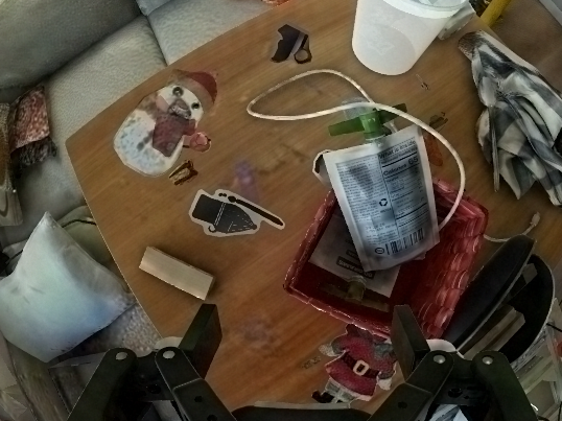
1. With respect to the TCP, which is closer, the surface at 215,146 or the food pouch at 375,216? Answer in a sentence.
Go with the food pouch at 375,216.
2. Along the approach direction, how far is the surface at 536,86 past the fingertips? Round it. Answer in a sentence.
It's 0.20 metres.
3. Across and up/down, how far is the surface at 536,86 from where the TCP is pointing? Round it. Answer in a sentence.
Shift 0.28 metres right and 0.15 metres up.
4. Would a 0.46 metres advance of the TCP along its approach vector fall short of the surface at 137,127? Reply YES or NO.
NO
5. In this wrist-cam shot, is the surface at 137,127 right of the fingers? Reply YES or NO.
NO
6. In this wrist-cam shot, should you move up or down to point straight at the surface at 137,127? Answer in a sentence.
The answer is up.
